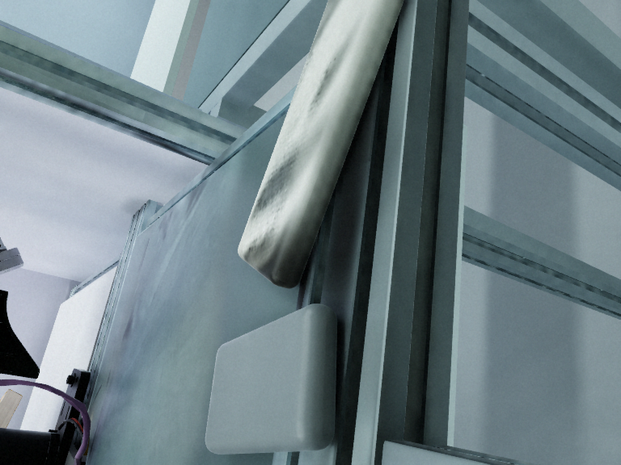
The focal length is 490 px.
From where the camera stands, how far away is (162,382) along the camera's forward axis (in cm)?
32.6

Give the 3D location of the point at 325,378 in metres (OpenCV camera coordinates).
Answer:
(0.005, 0.047, 0.158)

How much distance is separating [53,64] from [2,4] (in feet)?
4.34

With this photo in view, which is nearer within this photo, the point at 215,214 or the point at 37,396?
the point at 215,214

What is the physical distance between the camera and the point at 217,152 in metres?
0.39

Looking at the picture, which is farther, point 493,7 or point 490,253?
point 490,253

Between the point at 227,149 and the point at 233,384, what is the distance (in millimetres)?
224

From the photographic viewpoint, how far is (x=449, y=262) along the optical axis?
0.563ft

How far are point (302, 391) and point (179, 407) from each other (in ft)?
0.52

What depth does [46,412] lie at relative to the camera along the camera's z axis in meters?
0.85

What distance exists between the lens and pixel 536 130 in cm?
29.1

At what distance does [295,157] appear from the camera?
0.21 metres

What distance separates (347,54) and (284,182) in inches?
2.35

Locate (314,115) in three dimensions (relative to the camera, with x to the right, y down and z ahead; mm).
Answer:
(2, -50, 209)

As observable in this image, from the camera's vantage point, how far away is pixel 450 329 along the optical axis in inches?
6.51

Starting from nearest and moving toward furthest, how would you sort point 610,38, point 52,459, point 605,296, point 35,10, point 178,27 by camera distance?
point 610,38 < point 52,459 < point 605,296 < point 178,27 < point 35,10

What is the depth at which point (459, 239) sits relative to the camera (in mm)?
256
